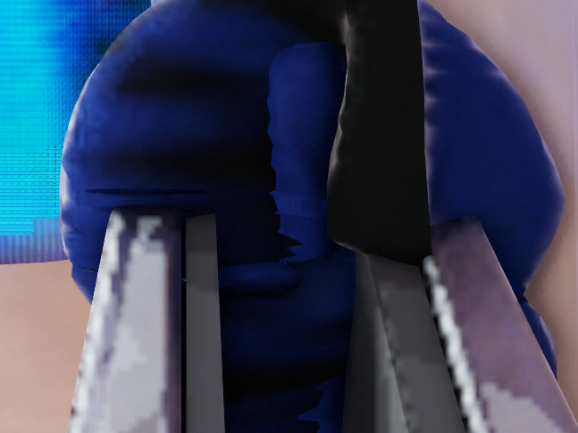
whether the spot at pixel (190, 395) is farther from the viewer than the spot at pixel (321, 281)
(Y/N)

N.

Depth estimate for the spot at pixel (296, 422), please. I need it in centimetres. A rough figure will do. Spell it out.

Ten centimetres.

From the spot at pixel (279, 38), how far is the spot at pixel (296, 422), in centimetres? A rough figure will do. Spell it out.

Three centimetres.

Please verify whether the lens is less than 20 centimetres from the spot at pixel (279, 38). (Y/N)

Y.

Next, the distance between the spot at pixel (321, 281) and the spot at pixel (438, 34). I need it in centimetres. A rough figure will do. Spell it out.

Two centimetres.

